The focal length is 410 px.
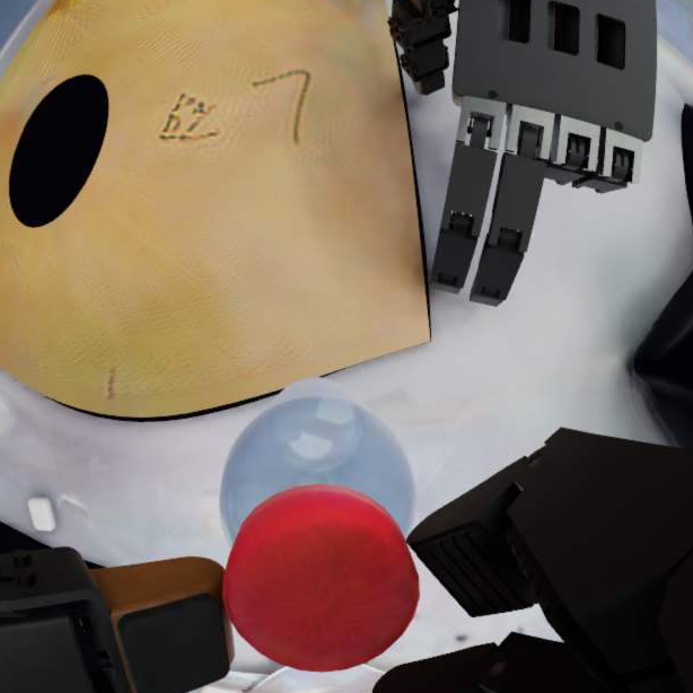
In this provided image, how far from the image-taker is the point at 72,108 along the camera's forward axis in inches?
11.75

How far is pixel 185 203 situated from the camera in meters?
0.308

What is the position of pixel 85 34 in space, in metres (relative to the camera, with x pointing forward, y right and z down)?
(0.295, -0.284, -0.347)

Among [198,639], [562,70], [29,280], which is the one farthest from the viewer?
[29,280]

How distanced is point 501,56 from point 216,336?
27.9 centimetres

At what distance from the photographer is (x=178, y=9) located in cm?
30.4

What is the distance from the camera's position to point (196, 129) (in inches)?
12.14

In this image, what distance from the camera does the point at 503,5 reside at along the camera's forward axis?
6.87 inches

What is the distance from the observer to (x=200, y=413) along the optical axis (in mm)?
312

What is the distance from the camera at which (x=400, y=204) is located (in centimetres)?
32.4

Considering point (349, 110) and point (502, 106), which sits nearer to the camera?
point (502, 106)

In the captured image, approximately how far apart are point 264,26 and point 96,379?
36.5 centimetres

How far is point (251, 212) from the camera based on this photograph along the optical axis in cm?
31.3

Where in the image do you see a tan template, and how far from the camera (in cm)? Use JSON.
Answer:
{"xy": [183, 281], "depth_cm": 30.9}

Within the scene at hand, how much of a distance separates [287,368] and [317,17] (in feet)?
1.132

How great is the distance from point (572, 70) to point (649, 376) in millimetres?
260

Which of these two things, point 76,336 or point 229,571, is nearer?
point 229,571

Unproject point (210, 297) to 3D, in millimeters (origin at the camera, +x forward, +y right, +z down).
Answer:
(311, -107, -39)
